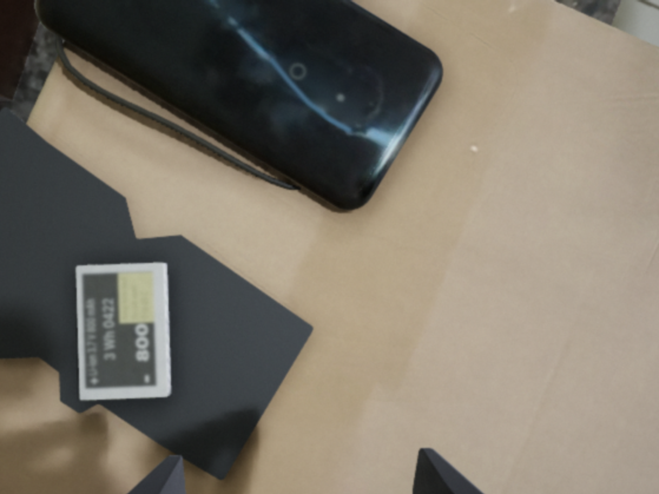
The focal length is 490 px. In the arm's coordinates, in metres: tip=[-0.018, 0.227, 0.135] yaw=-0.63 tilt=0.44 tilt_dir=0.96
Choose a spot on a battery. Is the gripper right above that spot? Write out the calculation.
Battery: pixel (124, 296)
Spot straight below the gripper: (300, 395)
Offset right in the picture ≈ -0.067 m
Offset up in the picture ≈ 0.038 m
Picture right, in the arm's axes = (cos(yaw), sin(yaw)) = (cos(-0.63), sin(-0.63)) = (0.808, -0.589)
Picture up, in the arm's axes = (-sin(yaw), cos(yaw)) = (0.589, 0.808)
Move = offset right × picture right + offset up × picture up = -0.067 × (0.808, -0.589) + 0.038 × (0.589, 0.808) = (-0.032, 0.070) m
New position = tip + move = (-0.018, 0.227) + (-0.032, 0.070) = (-0.050, 0.297) m
Length of the move = √((-0.032)² + 0.070²) = 0.077 m
Lined up (within 0.02 m)? 0.077 ≥ 0.02, so no
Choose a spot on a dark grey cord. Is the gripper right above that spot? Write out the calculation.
Dark grey cord: pixel (159, 118)
Spot straight below the gripper: (300, 395)
Offset right in the picture ≈ -0.056 m
Offset up in the picture ≈ 0.105 m
Picture right, in the arm's axes = (cos(yaw), sin(yaw)) = (cos(-0.63), sin(-0.63)) = (0.808, -0.589)
Picture up, in the arm's axes = (-sin(yaw), cos(yaw)) = (0.589, 0.808)
Move = offset right × picture right + offset up × picture up = -0.056 × (0.808, -0.589) + 0.105 × (0.589, 0.808) = (0.017, 0.118) m
New position = tip + move = (-0.018, 0.227) + (0.017, 0.118) = (-0.001, 0.345) m
Length of the move = √(0.017² + 0.118²) = 0.119 m
Lined up (within 0.02 m)? 0.119 ≥ 0.02, so no
